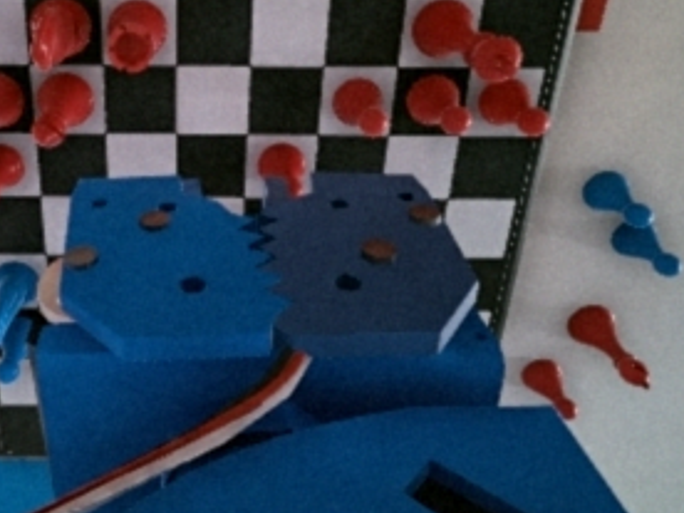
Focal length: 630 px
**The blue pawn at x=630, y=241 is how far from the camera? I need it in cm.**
25.3 cm from the camera.

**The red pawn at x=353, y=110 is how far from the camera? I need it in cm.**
18.1 cm from the camera.

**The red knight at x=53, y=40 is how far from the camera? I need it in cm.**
13.7 cm from the camera.

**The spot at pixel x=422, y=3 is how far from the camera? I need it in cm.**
17.9 cm from the camera.

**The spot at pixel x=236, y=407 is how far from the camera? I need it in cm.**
7.4 cm from the camera.

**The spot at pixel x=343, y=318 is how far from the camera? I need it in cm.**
8.1 cm from the camera.

